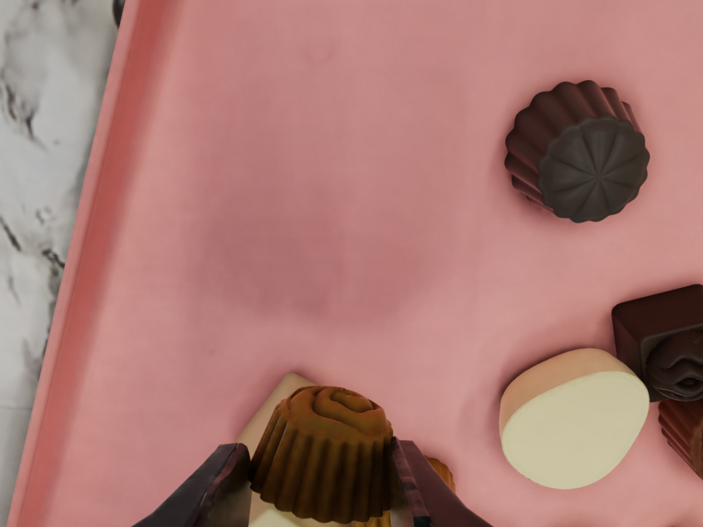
Operator: Determine the distance from point column 196, row 139 to the light brown chocolate at column 308, row 438. (Unit: inches) Just the number.
Robot: 2.6
Operator: Determine the distance from the dark square chocolate at column 679, row 339 to point column 386, row 398. (Unit: inches) Just the number.
Robot: 2.8
Operator: Determine the distance from the white oval chocolate at column 553, row 418 to the dark round chocolate at column 583, row 131. (Unit: inches) Just the number.
Robot: 2.7
Operator: Determine the distance from point column 329, row 272 to point column 280, row 517. (Unit: inches) Just the number.
Robot: 2.6
